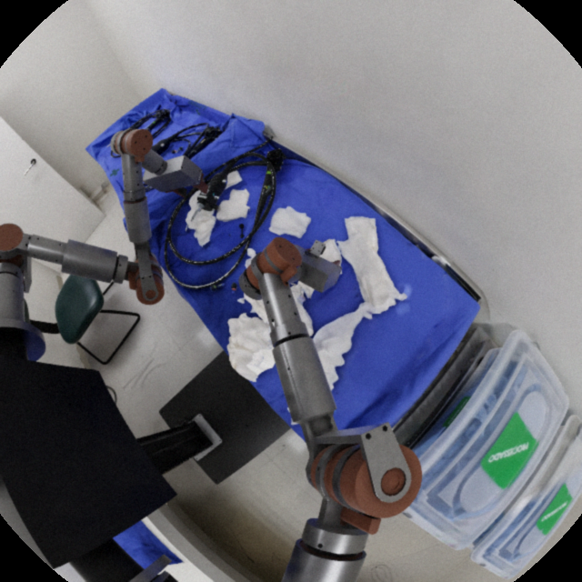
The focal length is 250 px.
1. the depth at the black endoscope connector cord at <273, 179> in inches? Digits only.
29.7
2. the depth at the flat gauze strip at <375, 274> in inches? Digits only.
26.3
3. the depth at the dark green stool at <84, 307> in inches? Digits only.
47.7
4. the depth at the crumpled gauze at <254, 341> in inches? Digits only.
25.2
5. the depth at the surface at <336, 437> in inches? Digits only.
8.1
6. the depth at the surface at <233, 437> in inches? Digits only.
39.0
7. From where the camera sits, does the surface at <22, 295> lie nearer than the surface at <280, 524>? Reply YES or NO.
YES.
8. What distance separates the surface at <187, 457> from the camera in inches? Digits only.
28.8
